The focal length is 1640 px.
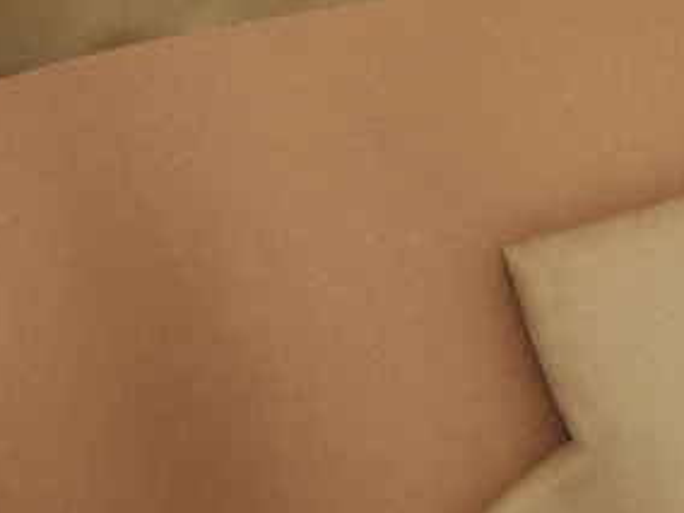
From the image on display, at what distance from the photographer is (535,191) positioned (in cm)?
32.3

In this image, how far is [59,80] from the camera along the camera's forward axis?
352 mm

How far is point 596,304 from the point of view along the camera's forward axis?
0.30 meters

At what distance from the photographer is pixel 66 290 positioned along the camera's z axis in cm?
33.0

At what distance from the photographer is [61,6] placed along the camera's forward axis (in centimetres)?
36.1

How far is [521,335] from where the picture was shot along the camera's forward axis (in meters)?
0.31

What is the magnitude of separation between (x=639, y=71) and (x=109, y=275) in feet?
0.37

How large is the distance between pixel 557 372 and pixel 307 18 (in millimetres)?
99

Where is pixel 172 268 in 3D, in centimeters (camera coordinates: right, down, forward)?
(-3.4, 0.2, 32.8)

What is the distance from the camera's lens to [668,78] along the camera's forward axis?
1.080 ft

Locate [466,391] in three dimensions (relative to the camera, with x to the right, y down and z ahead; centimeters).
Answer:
(2.3, 2.5, 30.8)

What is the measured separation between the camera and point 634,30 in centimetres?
33.5

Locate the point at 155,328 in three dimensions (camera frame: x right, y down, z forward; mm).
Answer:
(-37, 14, 323)

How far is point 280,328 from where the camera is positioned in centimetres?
31.9

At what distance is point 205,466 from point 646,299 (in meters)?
0.09
